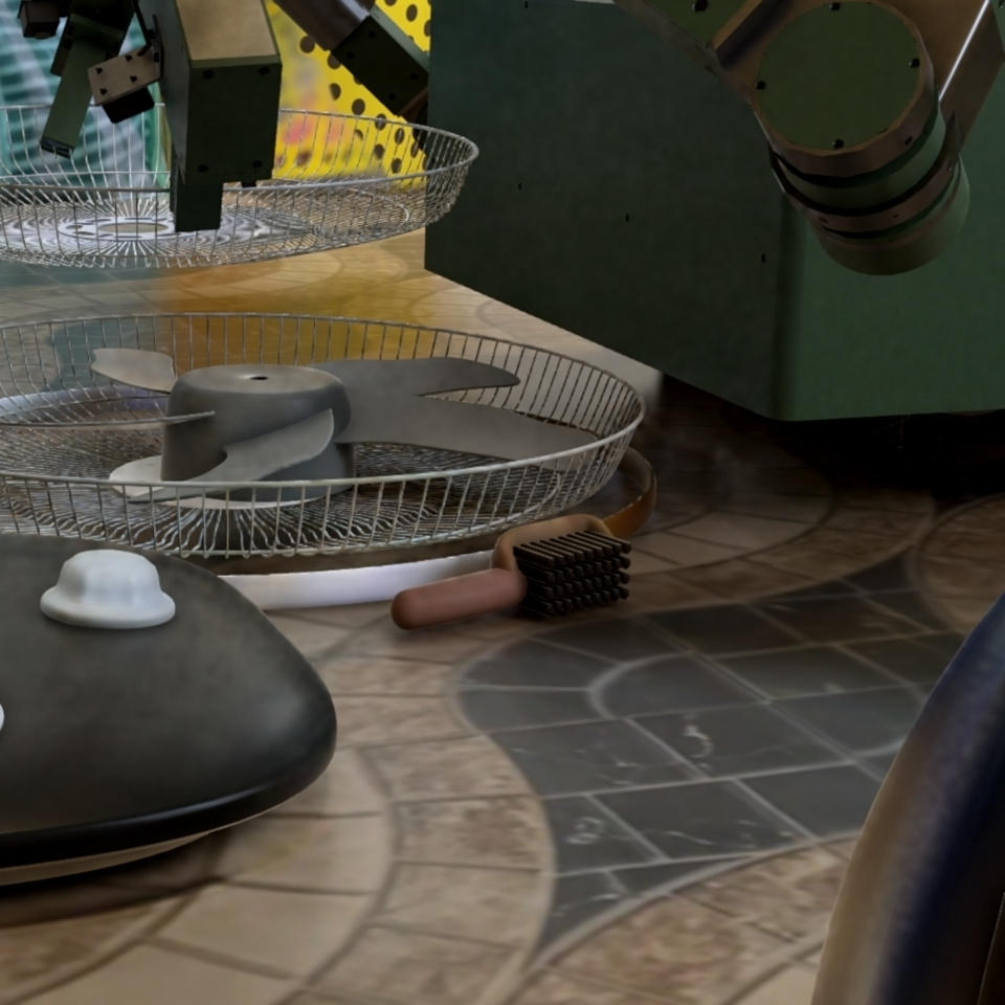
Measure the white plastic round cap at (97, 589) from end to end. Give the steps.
Real size ≈ 4.1 cm
Edges: (50, 589), (160, 589)
Size in pixels = 160 - 50 = 110 px
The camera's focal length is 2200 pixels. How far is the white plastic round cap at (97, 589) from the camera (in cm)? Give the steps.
Distance from the camera = focal length * real size / size in pixels = 2200 * 4.1 / 110 = 82.0 cm
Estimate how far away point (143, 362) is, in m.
1.288
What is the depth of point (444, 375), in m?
1.265
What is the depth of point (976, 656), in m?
0.250
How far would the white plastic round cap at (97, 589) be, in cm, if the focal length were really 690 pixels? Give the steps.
Distance from the camera = focal length * real size / size in pixels = 690 * 4.1 / 110 = 25.7 cm
